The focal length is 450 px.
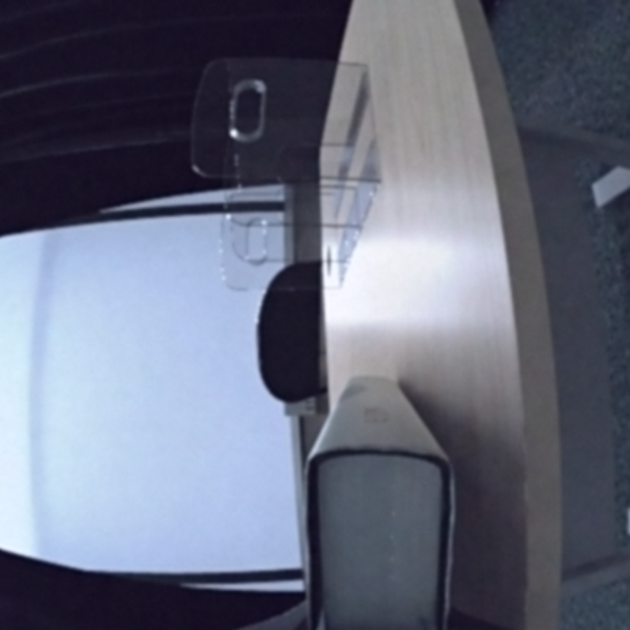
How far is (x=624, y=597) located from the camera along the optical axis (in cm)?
68.9

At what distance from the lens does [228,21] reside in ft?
4.57

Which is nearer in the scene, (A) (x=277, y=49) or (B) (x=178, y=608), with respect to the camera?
(B) (x=178, y=608)

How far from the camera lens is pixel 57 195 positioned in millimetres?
1640

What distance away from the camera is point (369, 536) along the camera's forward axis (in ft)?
0.34

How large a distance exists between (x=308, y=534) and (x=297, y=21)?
68.54 inches

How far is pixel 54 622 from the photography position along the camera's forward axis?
123.4 centimetres

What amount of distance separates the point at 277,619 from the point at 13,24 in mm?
1952

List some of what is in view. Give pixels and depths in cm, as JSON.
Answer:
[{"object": "white hardcover book", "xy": [390, 627], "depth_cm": 10.2}]

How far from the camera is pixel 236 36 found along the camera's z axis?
146.0 centimetres

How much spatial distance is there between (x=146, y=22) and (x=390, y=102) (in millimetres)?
1496

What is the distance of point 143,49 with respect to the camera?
4.746 feet

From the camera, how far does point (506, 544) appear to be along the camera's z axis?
14.5 centimetres

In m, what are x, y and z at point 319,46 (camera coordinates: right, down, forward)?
(-0.011, -1.028, 1.524)

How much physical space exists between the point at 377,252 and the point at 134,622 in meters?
1.59

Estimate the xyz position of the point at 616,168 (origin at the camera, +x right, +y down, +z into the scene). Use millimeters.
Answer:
(622, -333, 775)

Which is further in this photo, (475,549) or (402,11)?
(402,11)

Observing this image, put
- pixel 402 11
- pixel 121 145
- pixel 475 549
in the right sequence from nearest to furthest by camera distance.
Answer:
pixel 475 549 → pixel 402 11 → pixel 121 145
